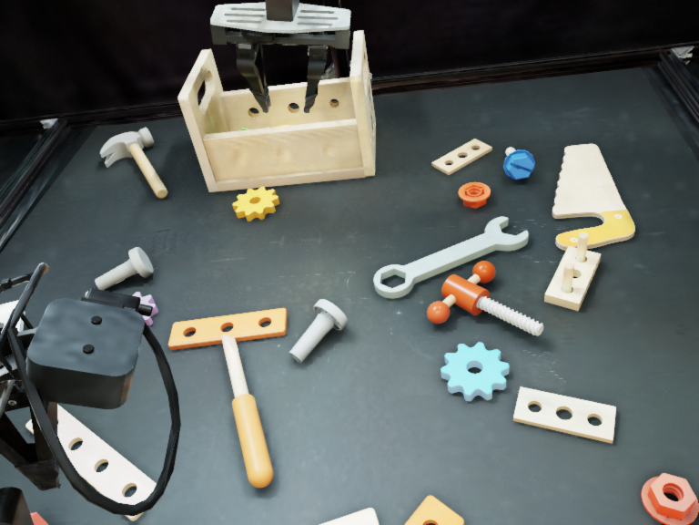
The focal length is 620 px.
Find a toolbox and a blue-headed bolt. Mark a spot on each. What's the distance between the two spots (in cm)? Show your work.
Toolbox: at (352, 145), depth ≈ 71.7 cm
Blue-headed bolt: at (522, 169), depth ≈ 68.0 cm
Difference in the image plane ≈ 18.9 cm
Depth difference = 71.7 - 68.0 = 3.7 cm
Distance = sqrt(difference in the image plane^2 + depth difference^2) = sqrt(18.9^2 + 3.7^2) = 19.3 cm
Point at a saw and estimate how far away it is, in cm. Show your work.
Position in the image: (584, 179)
Opposite edges: (554, 199), (618, 193)
Size in the image = sqrt((618 - 554)^2 + (199 - 193)^2) = 64 px
Actual size ≈ 6.5 cm
Depth = focal length * actual size / size in the image = 620 * 6.5 / 64 = 63.0 cm
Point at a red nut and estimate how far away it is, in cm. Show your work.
Position in the image: (652, 490)
Opposite edges: (648, 512), (692, 490)
Size in the image = sqrt((692 - 648)^2 + (512 - 490)^2) = 49 px
Actual size ≈ 3.1 cm
Depth = focal length * actual size / size in the image = 620 * 3.1 / 49 = 39.2 cm
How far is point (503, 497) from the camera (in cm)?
43.1
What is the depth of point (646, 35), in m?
0.84
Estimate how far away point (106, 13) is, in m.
0.85
